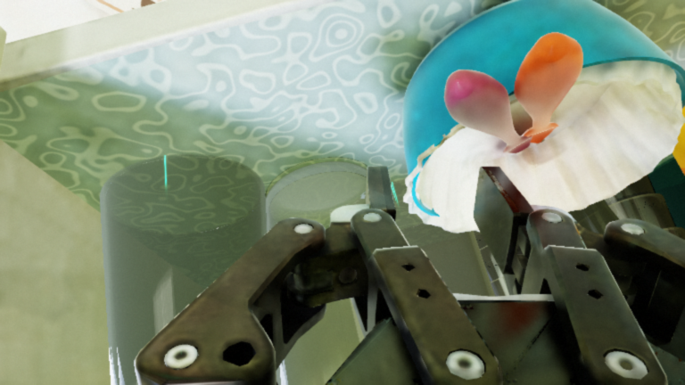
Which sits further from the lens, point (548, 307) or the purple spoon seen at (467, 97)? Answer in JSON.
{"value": "purple spoon seen at (467, 97)"}
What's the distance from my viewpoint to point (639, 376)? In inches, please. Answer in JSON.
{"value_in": 2.8}
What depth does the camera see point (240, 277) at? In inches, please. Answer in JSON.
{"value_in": 4.0}
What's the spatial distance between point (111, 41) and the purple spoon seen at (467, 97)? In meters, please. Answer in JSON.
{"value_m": 0.134}
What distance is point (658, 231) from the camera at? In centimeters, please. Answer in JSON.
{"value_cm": 12.0}
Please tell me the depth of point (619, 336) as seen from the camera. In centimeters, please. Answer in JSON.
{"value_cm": 8.0}
